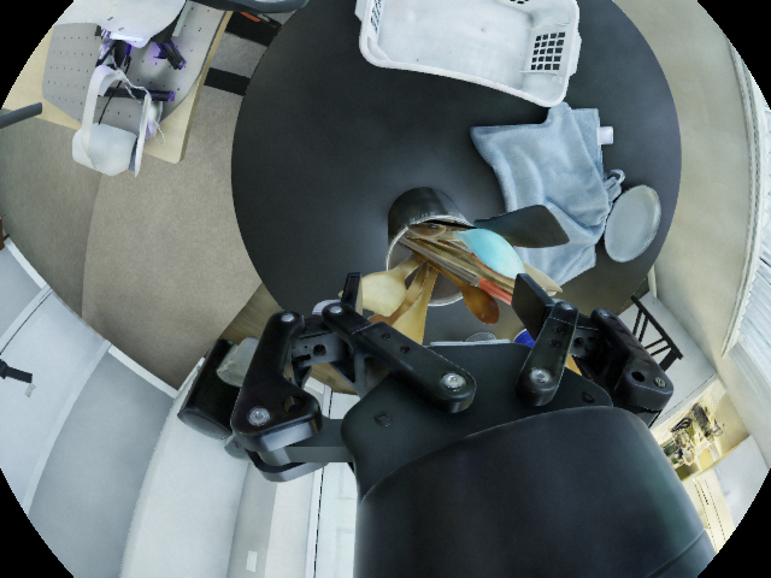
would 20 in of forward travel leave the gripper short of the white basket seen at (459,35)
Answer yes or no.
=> no
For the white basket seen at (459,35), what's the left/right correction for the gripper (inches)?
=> 3.4 in right
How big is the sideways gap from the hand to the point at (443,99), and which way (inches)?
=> 2.6 in right
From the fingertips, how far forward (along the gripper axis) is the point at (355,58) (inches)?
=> 12.7 in
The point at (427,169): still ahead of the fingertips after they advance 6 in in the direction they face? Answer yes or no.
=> yes
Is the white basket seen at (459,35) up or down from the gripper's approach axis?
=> up
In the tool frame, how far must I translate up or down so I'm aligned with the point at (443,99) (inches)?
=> 6.4 in up
